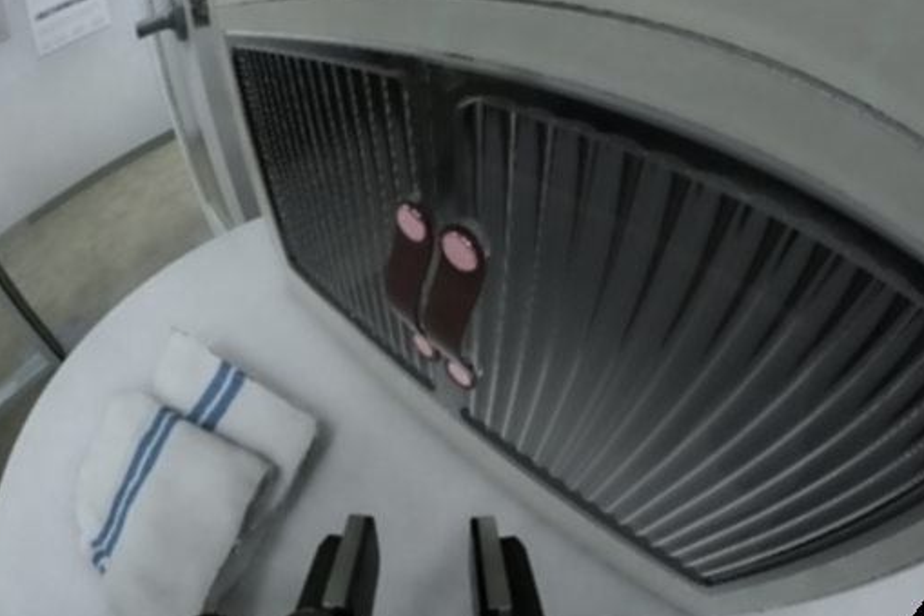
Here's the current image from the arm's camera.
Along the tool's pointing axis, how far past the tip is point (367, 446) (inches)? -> Something like 6.6 inches.
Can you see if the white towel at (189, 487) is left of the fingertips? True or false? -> True.
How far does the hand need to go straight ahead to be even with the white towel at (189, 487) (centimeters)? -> Looks like 9.4 centimeters.
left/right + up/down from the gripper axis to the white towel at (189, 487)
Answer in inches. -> Shift 6.1 inches left and 2.9 inches down.
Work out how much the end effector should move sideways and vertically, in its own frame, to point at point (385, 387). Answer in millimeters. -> Go 41 millimeters left and 34 millimeters down.
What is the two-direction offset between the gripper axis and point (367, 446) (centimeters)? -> Move 5.0 centimeters left and 6.6 centimeters down.
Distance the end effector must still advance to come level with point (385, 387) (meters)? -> About 0.208 meters along the axis.
